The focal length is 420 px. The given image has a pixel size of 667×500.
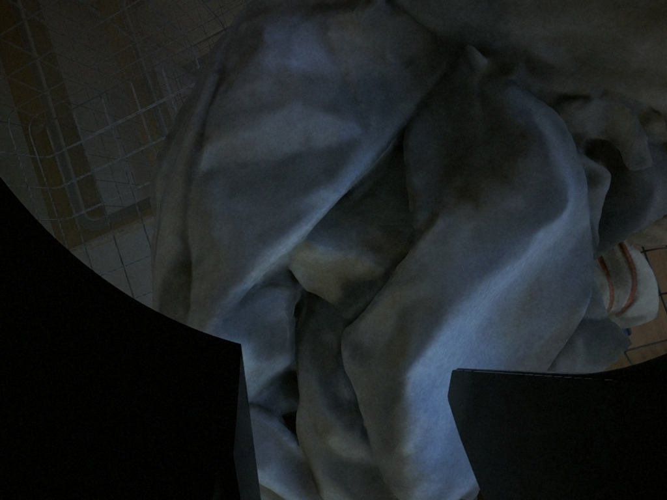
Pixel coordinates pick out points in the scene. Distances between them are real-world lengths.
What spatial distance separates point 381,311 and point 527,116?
102mm

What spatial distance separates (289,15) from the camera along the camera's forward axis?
199 mm

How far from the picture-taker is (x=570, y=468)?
0.214 feet

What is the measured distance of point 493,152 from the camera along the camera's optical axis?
7.03 inches

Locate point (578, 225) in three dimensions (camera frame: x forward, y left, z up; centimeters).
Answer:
(18.1, -10.7, 1.1)

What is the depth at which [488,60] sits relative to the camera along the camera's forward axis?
0.178 metres

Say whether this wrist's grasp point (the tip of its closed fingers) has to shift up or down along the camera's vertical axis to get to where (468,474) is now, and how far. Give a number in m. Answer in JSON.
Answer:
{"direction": "down", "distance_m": 0.049}

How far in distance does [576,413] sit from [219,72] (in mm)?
204

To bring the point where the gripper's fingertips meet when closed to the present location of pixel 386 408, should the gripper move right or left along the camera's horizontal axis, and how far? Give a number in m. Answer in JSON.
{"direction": "right", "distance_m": 0.022}

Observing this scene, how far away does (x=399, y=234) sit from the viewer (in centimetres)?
18.4

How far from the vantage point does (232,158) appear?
0.182m

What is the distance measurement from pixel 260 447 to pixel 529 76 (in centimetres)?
20.7

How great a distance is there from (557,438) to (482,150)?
14.0 centimetres

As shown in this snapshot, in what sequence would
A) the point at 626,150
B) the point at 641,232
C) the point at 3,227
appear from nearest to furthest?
the point at 3,227, the point at 626,150, the point at 641,232

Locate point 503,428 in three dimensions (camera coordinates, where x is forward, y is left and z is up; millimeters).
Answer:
(88, -36, -38)

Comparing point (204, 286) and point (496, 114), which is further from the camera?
point (496, 114)

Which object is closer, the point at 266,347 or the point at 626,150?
the point at 266,347

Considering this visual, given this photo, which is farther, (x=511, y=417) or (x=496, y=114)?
(x=496, y=114)

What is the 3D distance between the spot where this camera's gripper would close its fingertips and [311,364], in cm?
7.1

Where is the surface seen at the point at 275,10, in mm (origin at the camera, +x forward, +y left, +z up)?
(203, 28, 116)

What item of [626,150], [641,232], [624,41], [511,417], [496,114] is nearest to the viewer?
[511,417]

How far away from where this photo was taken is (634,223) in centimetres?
24.2

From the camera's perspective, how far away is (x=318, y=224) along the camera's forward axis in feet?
0.631

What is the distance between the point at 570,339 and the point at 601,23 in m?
0.144

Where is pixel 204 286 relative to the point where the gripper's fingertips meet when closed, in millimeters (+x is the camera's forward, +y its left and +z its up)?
(30, 46, 26)

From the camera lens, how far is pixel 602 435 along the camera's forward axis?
5.8 cm

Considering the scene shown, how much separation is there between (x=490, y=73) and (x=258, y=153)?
0.107 meters
